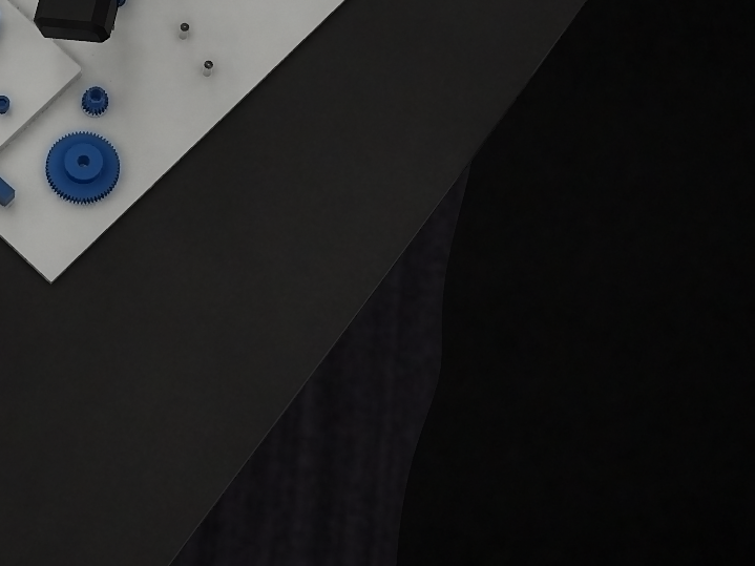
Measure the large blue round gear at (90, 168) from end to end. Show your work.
Actual size: about 6.3 cm
Endpoints: (45, 168), (119, 168)
Size in pixels = 119 - 45 = 74 px
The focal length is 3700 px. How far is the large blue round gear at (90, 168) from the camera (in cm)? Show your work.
Distance = focal length * actual size / size in pixels = 3700 * 6.3 / 74 = 315.0 cm
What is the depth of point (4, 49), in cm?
315.1
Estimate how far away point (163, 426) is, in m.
3.055
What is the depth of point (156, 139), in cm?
314.5
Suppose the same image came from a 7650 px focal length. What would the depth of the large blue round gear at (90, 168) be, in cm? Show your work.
Distance = focal length * actual size / size in pixels = 7650 * 6.3 / 74 = 651.3 cm
